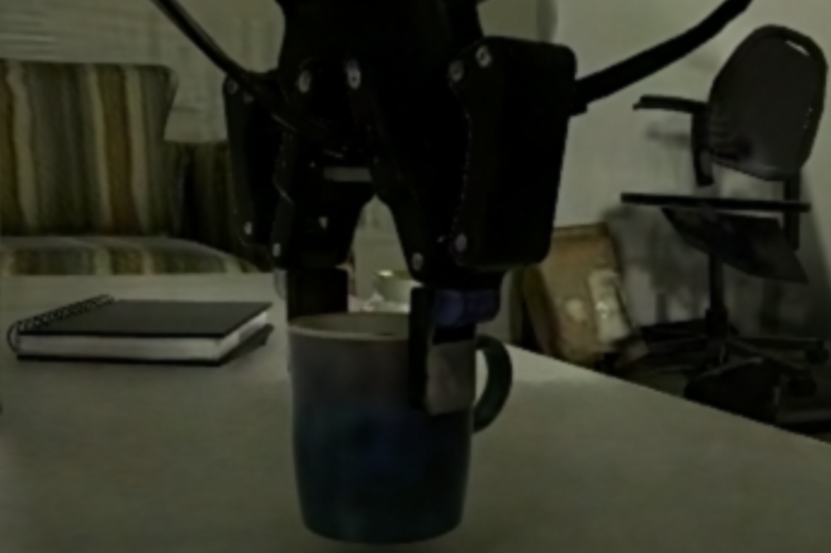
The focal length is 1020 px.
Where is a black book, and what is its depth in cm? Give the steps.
Position in the image: (143, 322)
Endpoints: (9, 326), (269, 335)
Size in pixels = sqrt((269 - 9)^2 + (335 - 326)^2) = 260 px
Actual size ≈ 19.3 cm
Depth = focal length * actual size / size in pixels = 1020 * 19.3 / 260 = 75.7 cm
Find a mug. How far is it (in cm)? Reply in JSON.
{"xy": [370, 498], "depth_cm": 30.9}
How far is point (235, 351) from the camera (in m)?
0.709
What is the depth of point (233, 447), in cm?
47.3
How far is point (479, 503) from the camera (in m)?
0.404
